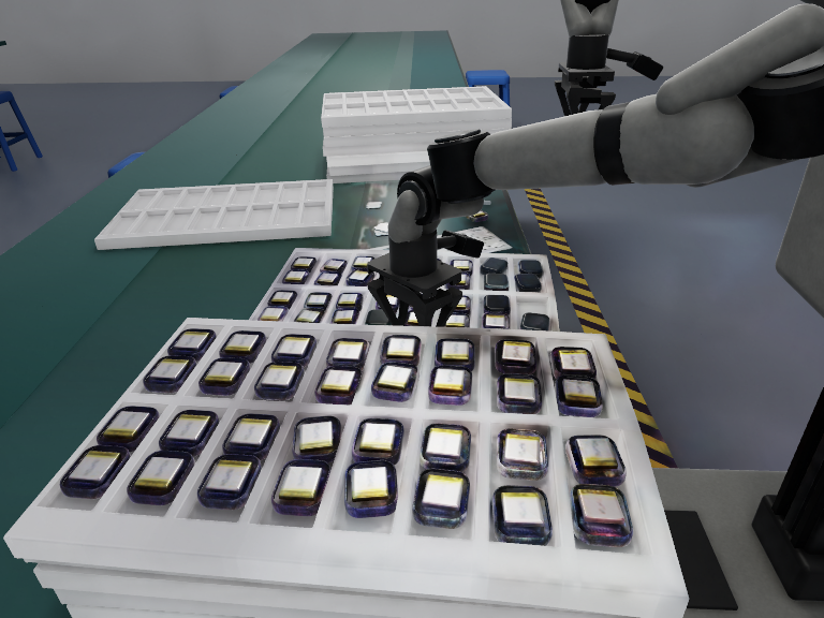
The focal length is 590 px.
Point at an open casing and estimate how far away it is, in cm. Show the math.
Pixel: (465, 357)
Endpoints: (435, 352), (475, 355)
Size in pixels = sqrt((475 - 435)^2 + (355 - 352)^2) = 40 px
Actual size: about 3.9 cm
Distance = focal length * actual size / size in pixels = 590 * 3.9 / 40 = 57.5 cm
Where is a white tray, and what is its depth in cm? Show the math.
Pixel: (184, 204)
Endpoints: (111, 220), (332, 206)
Size in pixels = sqrt((332 - 111)^2 + (220 - 206)^2) = 221 px
Actual size: about 45.9 cm
Distance = focal length * actual size / size in pixels = 590 * 45.9 / 221 = 122.5 cm
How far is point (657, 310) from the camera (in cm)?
216.3
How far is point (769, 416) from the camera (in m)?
1.656
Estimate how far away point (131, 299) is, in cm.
95.9
